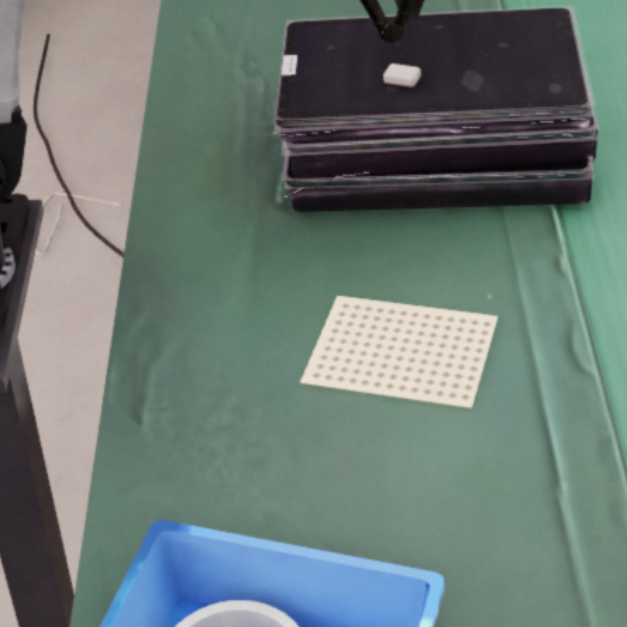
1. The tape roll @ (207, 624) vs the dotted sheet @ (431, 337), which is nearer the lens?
tape roll
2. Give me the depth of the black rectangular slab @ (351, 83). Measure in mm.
1053
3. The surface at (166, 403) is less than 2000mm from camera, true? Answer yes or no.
yes
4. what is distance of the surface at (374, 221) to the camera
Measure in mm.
1058
